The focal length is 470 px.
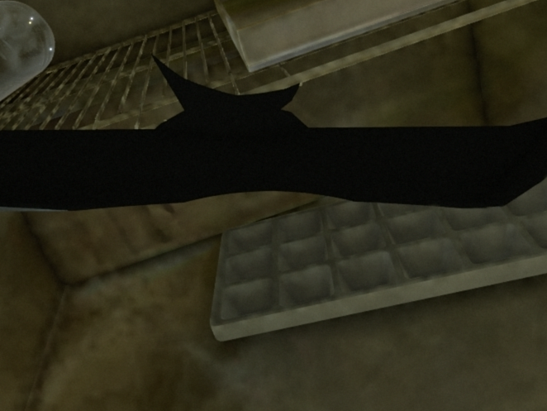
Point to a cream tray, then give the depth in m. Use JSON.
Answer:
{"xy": [279, 8], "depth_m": 0.284}

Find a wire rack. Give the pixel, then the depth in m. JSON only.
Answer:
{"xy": [438, 29], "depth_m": 0.166}

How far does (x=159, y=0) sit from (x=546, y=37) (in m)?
0.30

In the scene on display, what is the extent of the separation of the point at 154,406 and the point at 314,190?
0.31 metres

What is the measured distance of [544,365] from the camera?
0.807 ft

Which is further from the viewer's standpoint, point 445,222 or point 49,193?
point 445,222

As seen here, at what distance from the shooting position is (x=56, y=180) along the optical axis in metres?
0.02

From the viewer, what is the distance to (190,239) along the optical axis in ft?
1.41

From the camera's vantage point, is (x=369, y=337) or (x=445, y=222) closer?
(x=369, y=337)

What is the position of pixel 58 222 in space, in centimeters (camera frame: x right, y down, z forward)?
(-18.6, 1.5, 40.5)

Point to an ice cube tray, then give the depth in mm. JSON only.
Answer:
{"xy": [337, 235], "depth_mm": 351}

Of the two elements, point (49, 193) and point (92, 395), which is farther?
point (92, 395)

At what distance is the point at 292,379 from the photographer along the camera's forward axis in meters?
0.28

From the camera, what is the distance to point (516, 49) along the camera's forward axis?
13.53 inches

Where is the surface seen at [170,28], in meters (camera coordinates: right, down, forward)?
(-0.086, -0.147, 0.385)

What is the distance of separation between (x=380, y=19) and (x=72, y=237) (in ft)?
1.07

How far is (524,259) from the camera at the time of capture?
0.28m

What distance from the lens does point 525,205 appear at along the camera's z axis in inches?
13.20

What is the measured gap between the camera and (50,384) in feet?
1.10

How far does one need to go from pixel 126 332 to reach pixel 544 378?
10.70 inches
